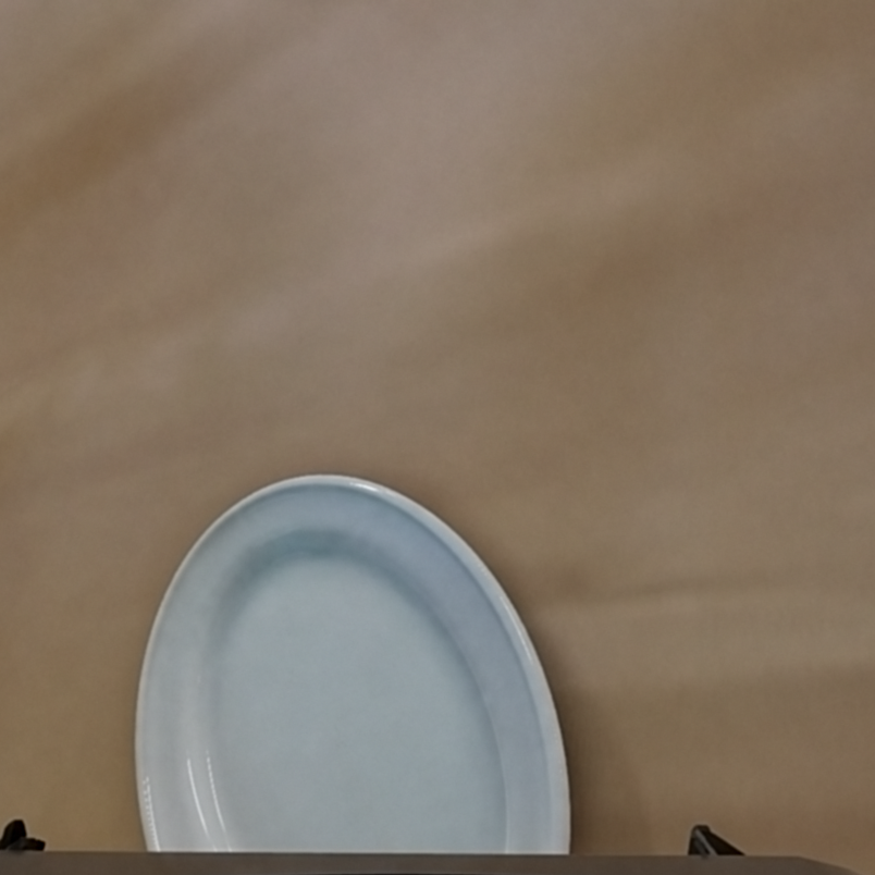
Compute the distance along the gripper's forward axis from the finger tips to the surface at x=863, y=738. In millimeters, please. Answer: 58 millimeters.
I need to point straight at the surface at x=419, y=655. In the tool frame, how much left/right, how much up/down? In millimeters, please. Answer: Right by 7 millimeters, down by 53 millimeters.
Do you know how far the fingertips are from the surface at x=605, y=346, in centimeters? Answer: 17.9 centimeters.
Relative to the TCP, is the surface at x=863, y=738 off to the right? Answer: Yes.
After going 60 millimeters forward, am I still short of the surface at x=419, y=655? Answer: Yes.
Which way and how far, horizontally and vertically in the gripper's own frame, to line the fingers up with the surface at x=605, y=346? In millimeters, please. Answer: Right by 59 millimeters, up by 16 millimeters.
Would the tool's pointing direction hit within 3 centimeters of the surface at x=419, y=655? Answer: No.
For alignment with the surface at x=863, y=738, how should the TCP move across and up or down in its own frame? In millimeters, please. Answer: Right by 95 millimeters, down by 31 millimeters.
